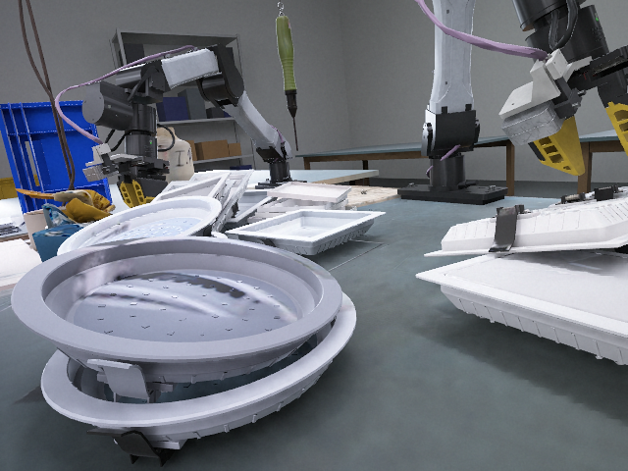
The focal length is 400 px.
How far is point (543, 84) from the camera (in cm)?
31.9
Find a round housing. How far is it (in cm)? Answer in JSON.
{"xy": [162, 304], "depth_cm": 23.8}
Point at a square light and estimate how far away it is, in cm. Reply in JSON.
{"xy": [611, 220], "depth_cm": 26.3}
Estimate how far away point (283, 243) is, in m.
0.46
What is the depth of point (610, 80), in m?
0.34
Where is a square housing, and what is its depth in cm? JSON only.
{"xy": [323, 235], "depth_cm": 42.6}
